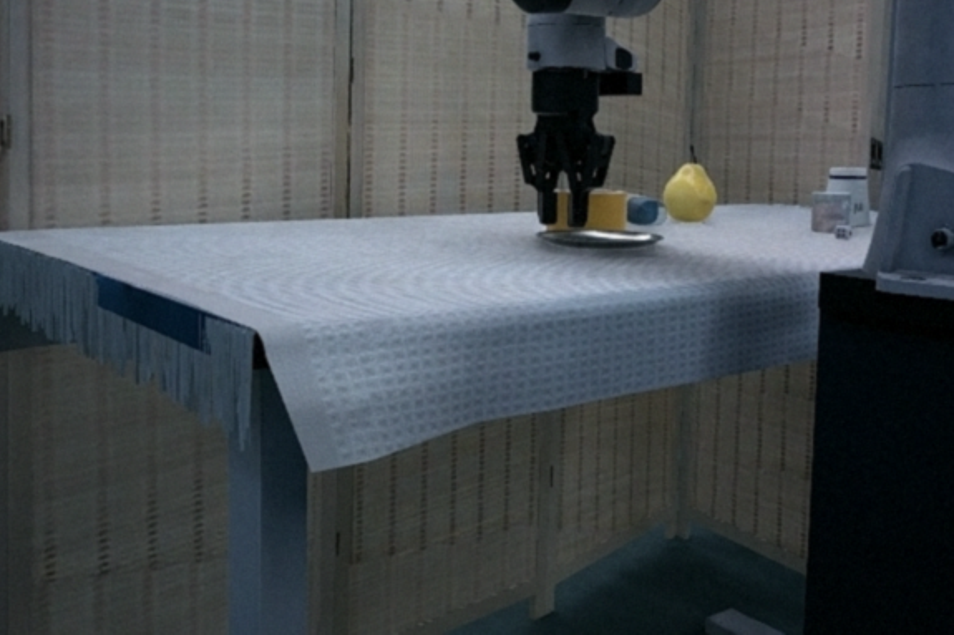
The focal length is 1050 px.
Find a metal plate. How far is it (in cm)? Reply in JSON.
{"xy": [611, 242], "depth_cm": 107.4}
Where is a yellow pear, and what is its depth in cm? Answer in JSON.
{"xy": [686, 189], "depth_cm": 150.7}
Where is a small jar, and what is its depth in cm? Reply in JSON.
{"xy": [832, 213], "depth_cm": 138.6}
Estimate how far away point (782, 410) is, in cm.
211.5
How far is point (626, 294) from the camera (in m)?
0.806
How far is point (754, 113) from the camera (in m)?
2.157
